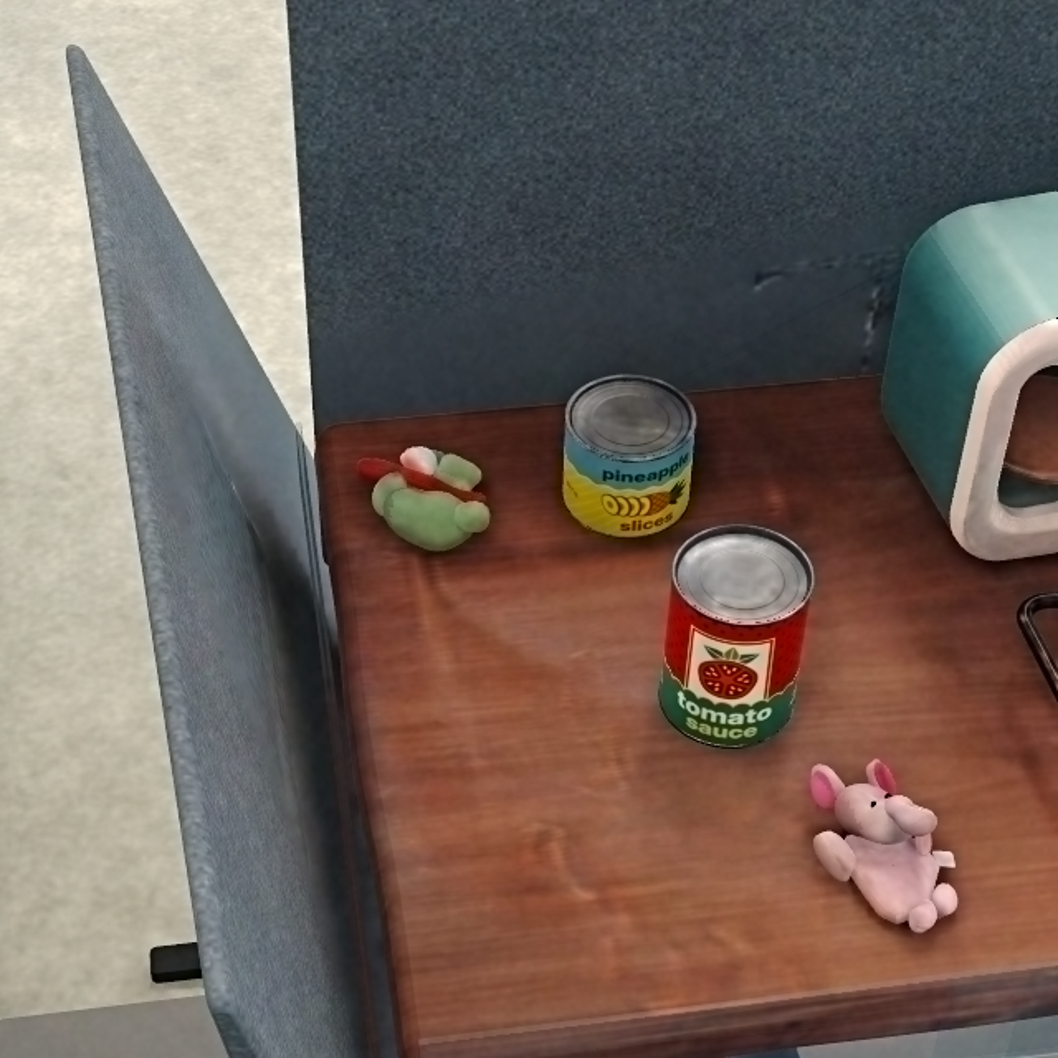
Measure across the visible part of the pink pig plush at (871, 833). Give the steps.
Actual size ≈ 8.4 cm
Edges: (811, 773), (950, 912)
Size in pixels = √((950 - 811)² + (912 - 773)²) = 197 px
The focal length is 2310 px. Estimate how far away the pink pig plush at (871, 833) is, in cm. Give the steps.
Distance = focal length × actual size / size in pixels = 2310 × 8.4 / 197 = 98.5 cm
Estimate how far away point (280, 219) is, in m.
2.441
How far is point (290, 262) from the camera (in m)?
2.388
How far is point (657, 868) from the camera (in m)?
1.002
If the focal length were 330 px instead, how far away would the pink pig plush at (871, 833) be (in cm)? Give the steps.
Distance = focal length × actual size / size in pixels = 330 × 8.4 / 197 = 14.1 cm
